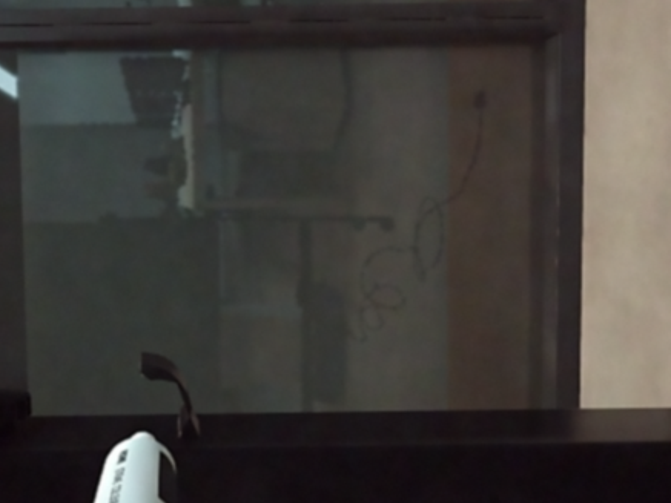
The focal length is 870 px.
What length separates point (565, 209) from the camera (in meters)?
1.940

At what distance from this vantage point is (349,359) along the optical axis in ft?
6.404

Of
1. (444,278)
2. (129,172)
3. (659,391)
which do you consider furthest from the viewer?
(444,278)

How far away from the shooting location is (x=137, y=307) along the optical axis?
1.868 m

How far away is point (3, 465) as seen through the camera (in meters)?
0.218

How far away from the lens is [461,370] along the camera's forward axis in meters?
1.995

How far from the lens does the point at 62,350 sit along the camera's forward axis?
1.845 meters

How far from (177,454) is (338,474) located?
44 mm

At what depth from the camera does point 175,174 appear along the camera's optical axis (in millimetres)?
1869

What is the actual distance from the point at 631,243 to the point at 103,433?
1628mm

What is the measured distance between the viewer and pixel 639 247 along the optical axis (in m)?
1.719

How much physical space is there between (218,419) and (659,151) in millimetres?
1530

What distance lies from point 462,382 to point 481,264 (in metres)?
0.266

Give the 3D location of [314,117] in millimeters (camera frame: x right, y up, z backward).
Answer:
(-52, 291, -1914)

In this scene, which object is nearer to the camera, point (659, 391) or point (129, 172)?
point (659, 391)

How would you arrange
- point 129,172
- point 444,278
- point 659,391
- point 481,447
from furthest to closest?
point 444,278, point 129,172, point 659,391, point 481,447

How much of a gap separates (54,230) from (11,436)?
168.2cm

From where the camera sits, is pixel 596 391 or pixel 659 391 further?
pixel 596 391

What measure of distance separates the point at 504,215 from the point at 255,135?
0.574 metres

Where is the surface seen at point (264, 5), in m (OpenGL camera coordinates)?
(-0.150, 0.508, -1.811)

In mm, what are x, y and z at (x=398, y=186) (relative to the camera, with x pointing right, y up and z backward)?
(130, 141, -1952)

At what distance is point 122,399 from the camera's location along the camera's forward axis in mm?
1872

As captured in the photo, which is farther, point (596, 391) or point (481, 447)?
point (596, 391)
